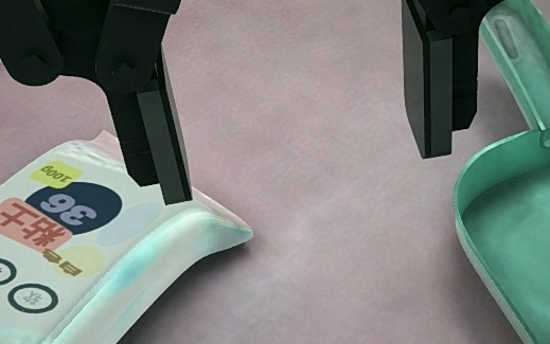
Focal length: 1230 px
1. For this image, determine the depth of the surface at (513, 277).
49.9 centimetres
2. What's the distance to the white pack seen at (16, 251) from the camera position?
44.5 centimetres
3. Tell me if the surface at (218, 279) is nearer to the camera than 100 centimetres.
yep
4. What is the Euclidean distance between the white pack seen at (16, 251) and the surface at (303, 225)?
12.8 centimetres
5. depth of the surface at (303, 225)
51.6 centimetres
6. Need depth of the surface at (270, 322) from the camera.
48.3 centimetres
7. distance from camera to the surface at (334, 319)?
48.7 centimetres
